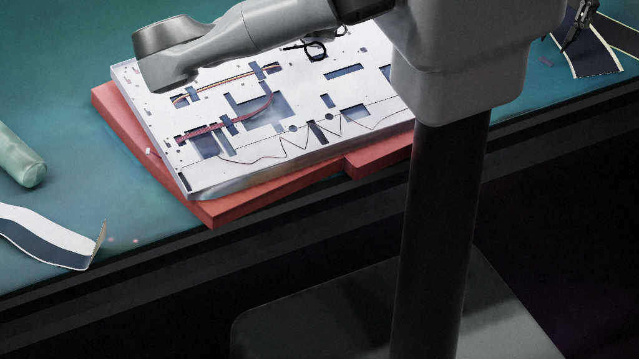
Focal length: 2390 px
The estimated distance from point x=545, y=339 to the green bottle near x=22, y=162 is 1.15m.
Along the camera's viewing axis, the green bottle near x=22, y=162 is 4.23m out.
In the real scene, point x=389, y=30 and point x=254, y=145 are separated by 0.45m, point to point.
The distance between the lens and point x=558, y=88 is 4.53m.
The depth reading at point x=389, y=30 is 3.94m.
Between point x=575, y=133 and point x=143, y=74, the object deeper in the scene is point x=575, y=133.
